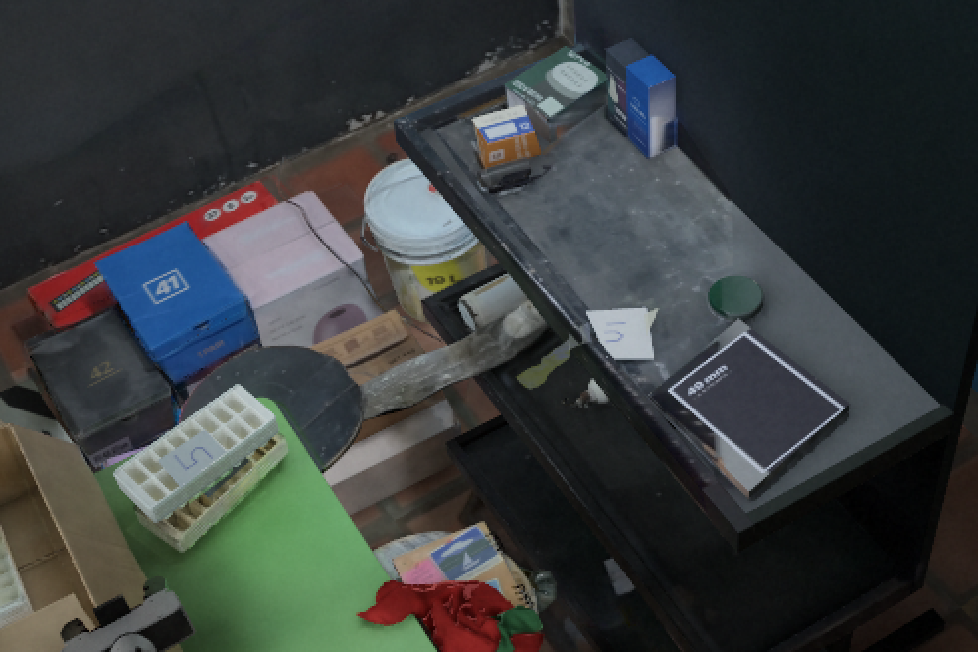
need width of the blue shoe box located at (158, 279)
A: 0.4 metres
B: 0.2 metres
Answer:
B
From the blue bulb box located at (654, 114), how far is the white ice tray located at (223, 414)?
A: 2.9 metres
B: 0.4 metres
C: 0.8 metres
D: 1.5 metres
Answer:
C
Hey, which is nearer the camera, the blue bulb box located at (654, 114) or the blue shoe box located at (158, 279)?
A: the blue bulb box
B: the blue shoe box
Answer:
A
